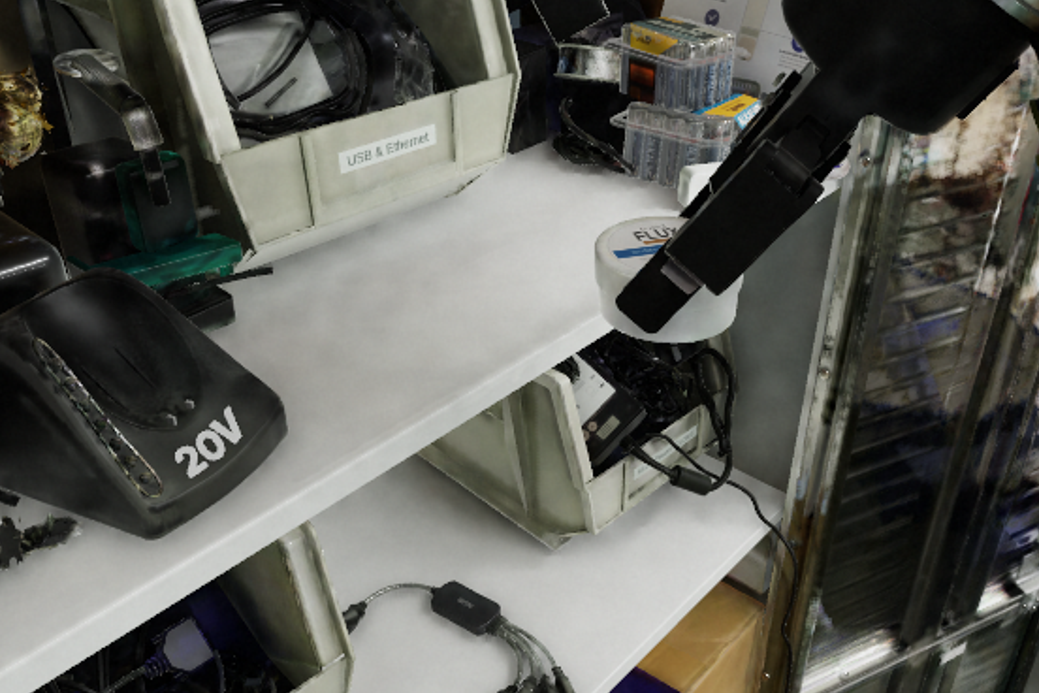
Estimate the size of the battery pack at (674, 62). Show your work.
True size ≈ 8.9 cm
Edges: (604, 44), (731, 78)
Size in pixels = sqrt((731 - 604)^2 + (78 - 44)^2) = 131 px
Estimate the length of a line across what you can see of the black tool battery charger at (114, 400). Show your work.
True size ≈ 9.2 cm
Edges: (32, 498), (185, 316)
Size in pixels = sqrt((185 - 32)^2 + (498 - 316)^2) = 238 px
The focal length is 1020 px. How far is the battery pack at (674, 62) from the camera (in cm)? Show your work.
Depth = focal length * true size / size in pixels = 1020 * 8.9 / 131 = 69.3 cm
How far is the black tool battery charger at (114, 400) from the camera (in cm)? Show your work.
Depth = focal length * true size / size in pixels = 1020 * 9.2 / 238 = 39.4 cm
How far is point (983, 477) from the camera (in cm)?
94.7
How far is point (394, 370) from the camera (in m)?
0.495
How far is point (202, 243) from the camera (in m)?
0.507
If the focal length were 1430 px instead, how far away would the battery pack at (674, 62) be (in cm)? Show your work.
Depth = focal length * true size / size in pixels = 1430 * 8.9 / 131 = 97.2 cm
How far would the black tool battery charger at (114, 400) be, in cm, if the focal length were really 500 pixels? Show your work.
Depth = focal length * true size / size in pixels = 500 * 9.2 / 238 = 19.3 cm
